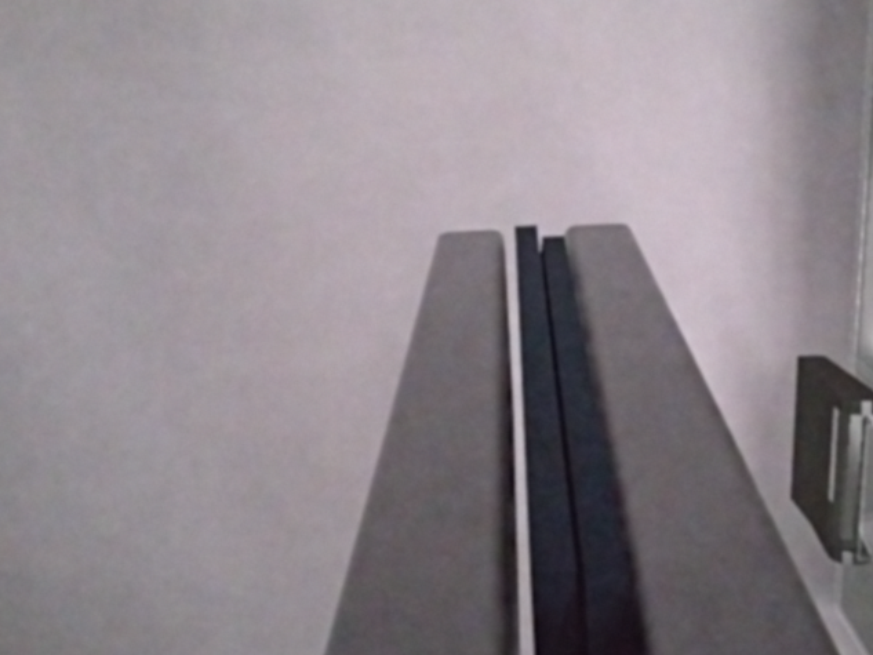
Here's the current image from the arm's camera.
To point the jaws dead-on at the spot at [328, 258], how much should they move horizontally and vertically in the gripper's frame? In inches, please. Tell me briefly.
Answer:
Move 1.3 in to the left and 0.8 in down.
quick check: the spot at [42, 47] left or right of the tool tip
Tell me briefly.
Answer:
Measured against the claw, the spot at [42, 47] lies left.
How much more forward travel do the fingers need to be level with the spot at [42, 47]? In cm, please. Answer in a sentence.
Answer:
Along the tool axis, the spot at [42, 47] sits beyond the tool tip by 8.4 cm.
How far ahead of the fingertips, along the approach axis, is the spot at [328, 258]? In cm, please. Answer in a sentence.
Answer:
Along the tool axis, the spot at [328, 258] sits beyond the tool tip by 7.9 cm.
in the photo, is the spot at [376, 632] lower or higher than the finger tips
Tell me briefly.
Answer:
In the photo, the spot at [376, 632] appears lower than the finger tips.
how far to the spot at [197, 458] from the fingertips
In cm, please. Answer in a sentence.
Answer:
The gap from the gripper tips to the spot at [197, 458] is around 10.8 cm.
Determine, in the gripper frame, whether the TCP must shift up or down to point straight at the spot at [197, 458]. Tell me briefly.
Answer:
It's down in the gripper's frame.
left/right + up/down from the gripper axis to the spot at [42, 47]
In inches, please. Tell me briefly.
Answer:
It's 3.1 in to the left and 0.6 in up.
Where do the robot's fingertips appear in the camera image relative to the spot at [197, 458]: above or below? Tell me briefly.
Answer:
The robot's fingertips appear above the spot at [197, 458] in the camera image.
